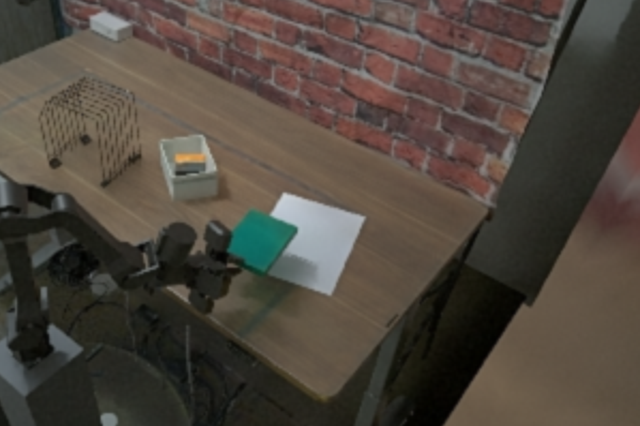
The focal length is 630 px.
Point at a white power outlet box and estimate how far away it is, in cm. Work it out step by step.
Pixel: (116, 31)
Endpoints: (91, 17), (130, 36)
Apparent size = sqrt((130 - 91)**2 + (36 - 17)**2) = 43 px
Physical size ~ 15.0 cm
Depth = focal length * physical size / apparent size = 630 * 15.0 / 43 = 219.8 cm
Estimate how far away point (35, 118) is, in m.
1.803
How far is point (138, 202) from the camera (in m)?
1.569
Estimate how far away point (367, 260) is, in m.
1.463
